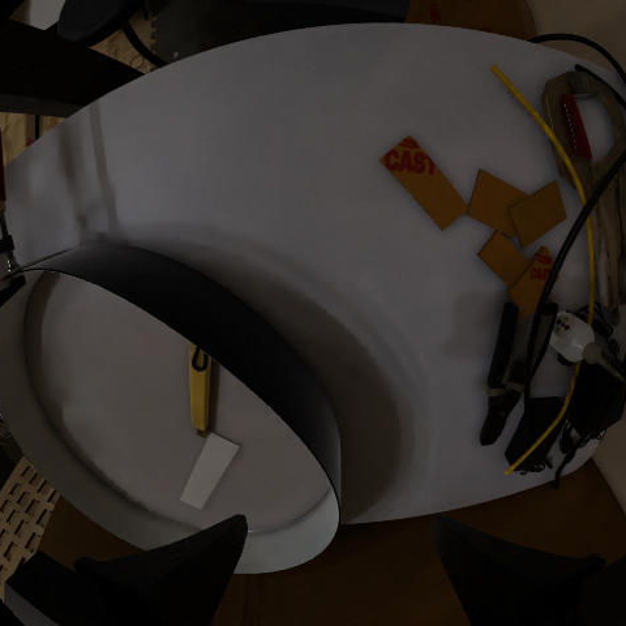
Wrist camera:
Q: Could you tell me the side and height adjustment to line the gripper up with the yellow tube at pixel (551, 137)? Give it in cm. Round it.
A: 18 cm right; 24 cm up
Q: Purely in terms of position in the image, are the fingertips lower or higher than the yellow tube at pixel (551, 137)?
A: lower
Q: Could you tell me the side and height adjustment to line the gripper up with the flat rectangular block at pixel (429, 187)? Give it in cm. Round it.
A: 7 cm right; 19 cm up
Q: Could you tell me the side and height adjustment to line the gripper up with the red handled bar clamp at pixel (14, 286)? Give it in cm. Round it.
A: 30 cm left; 12 cm up
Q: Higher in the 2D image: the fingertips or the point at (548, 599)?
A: the fingertips
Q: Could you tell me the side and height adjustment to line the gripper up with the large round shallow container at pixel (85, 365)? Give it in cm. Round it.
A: 32 cm left; 2 cm up
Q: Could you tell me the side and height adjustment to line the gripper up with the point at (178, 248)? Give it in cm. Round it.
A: 14 cm left; 14 cm up
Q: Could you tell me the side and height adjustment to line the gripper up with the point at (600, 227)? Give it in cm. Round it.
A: 26 cm right; 17 cm up
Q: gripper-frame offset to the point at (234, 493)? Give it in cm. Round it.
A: 15 cm left; 18 cm down; 24 cm forward
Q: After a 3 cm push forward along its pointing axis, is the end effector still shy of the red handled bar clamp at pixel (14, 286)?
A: yes
